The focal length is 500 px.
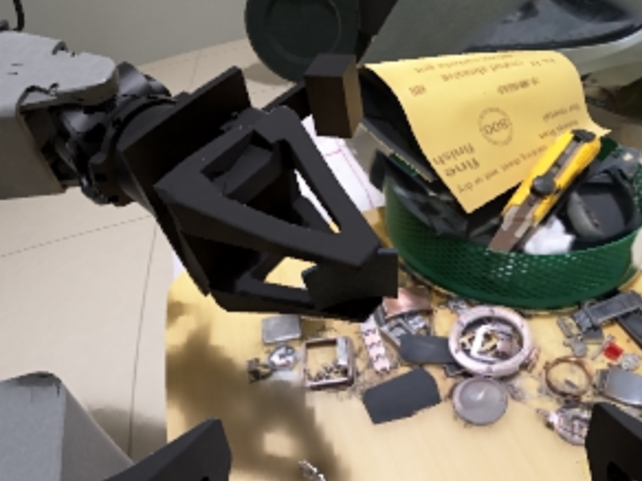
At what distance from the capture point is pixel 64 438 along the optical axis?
395mm

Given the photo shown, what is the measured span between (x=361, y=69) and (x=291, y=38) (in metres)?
1.270

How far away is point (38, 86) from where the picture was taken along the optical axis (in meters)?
0.262

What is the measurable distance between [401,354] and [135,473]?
0.302 meters

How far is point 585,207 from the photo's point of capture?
15.81 inches

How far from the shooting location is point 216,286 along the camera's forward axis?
0.737 feet

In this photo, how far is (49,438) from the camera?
39.0 centimetres

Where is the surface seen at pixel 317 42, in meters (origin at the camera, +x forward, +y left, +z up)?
(1.541, 0.025, 0.641)

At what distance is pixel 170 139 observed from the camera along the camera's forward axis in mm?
204

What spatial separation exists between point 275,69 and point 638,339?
1.512m

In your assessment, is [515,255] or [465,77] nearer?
[515,255]

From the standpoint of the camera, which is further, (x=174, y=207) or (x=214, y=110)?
(x=214, y=110)

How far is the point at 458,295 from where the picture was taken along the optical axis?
1.319ft

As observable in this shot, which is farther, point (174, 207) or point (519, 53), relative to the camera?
point (519, 53)

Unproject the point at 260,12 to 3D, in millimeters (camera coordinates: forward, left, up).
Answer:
(1515, 217, 741)

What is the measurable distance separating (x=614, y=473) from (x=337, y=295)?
0.418 feet

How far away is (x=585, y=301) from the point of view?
1.208 ft
